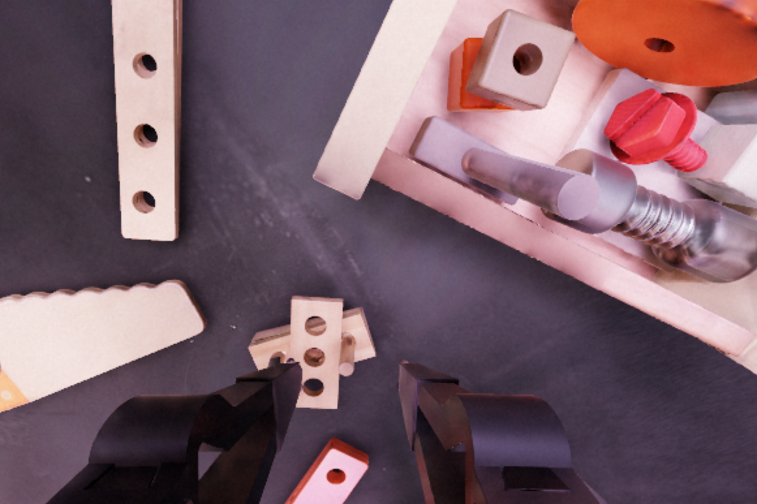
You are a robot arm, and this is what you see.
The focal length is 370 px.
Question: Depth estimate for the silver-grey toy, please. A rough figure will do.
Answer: Approximately 6 in.

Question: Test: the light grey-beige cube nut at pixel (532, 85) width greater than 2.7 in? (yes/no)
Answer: No.

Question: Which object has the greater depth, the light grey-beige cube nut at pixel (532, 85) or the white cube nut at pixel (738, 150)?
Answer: The white cube nut.

